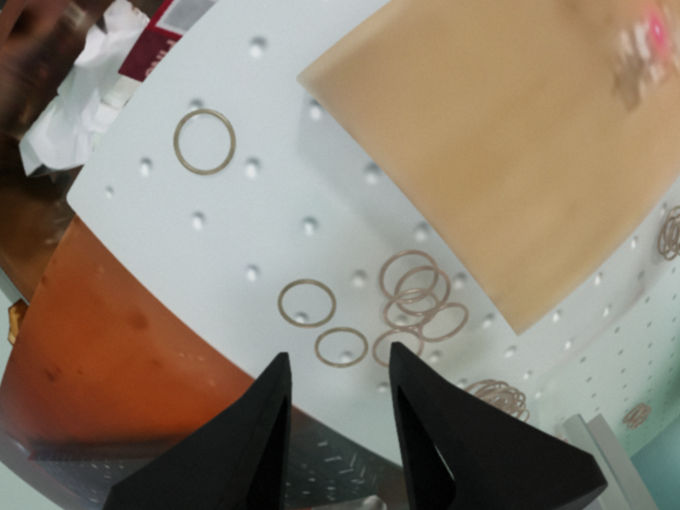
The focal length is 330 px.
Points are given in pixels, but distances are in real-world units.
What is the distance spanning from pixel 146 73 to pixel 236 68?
126 millimetres

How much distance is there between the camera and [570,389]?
0.487ft

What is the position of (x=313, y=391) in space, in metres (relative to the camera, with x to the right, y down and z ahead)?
(-0.011, 0.058, 0.134)

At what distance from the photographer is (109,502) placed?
3.3 centimetres

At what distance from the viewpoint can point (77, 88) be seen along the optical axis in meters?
0.163

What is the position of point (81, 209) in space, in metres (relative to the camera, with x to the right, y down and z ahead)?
(-0.095, -0.015, 0.096)

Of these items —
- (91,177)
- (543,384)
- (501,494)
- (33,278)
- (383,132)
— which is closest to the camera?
(501,494)

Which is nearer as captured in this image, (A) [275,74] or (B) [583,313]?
(A) [275,74]

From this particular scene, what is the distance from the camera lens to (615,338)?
13.4 cm

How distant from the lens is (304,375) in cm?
13.0

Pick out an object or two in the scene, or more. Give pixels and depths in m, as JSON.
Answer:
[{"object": "ring", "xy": [212, 171], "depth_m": 0.091}, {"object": "wooden block", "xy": [516, 143], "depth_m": 0.066}]

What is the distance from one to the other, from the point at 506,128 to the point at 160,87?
0.314ft

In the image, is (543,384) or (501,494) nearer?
(501,494)

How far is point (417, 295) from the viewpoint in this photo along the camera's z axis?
114 mm

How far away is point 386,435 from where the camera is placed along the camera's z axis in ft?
0.495

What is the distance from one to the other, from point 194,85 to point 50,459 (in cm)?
43.5

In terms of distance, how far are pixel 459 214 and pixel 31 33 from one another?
0.813 feet

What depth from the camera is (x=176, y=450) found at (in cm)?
5.0
